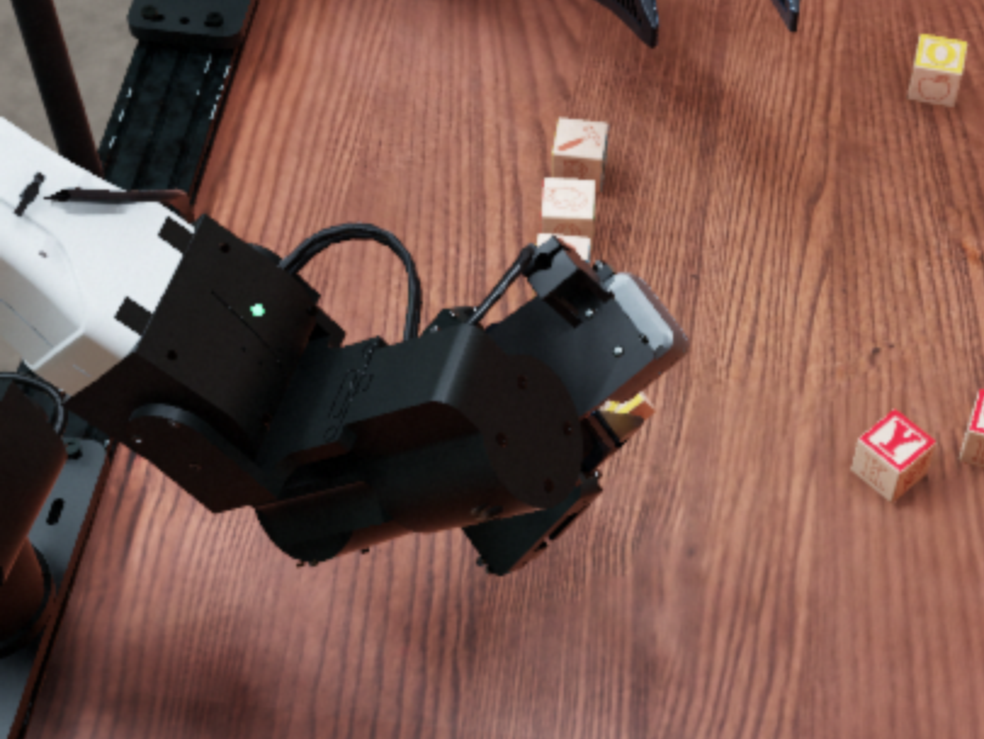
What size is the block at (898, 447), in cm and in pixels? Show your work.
Actual size ≈ 3.9 cm
Edges: (870, 484), (916, 425)
Size in the image = sqrt((916 - 870)^2 + (484 - 425)^2) = 75 px
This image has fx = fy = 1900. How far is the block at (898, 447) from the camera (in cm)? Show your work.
Distance from the camera = focal length * actual size / size in the image = 1900 * 3.9 / 75 = 98.8 cm
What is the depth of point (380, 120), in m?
1.156
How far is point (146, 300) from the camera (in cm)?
65.8
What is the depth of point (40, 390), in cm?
96.5
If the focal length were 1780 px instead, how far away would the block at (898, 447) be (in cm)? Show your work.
Distance from the camera = focal length * actual size / size in the image = 1780 * 3.9 / 75 = 92.6 cm
